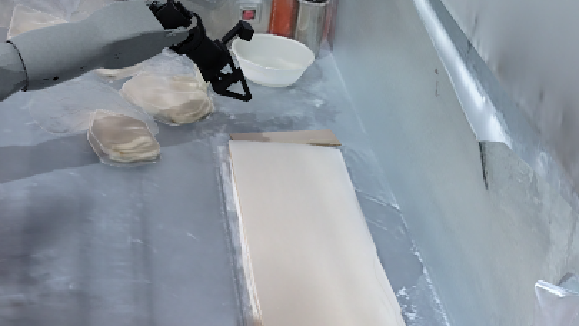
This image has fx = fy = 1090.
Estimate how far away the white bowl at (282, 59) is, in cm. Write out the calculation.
Real size ≈ 18.4 cm
Edges: (237, 60), (314, 60)
Apparent size = 314 - 237 = 77 px
Distance = focal length × real size / apparent size = 1090 × 18.4 / 77 = 260.5 cm
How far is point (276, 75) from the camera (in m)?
2.539
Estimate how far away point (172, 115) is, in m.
2.327
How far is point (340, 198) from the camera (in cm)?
208.7
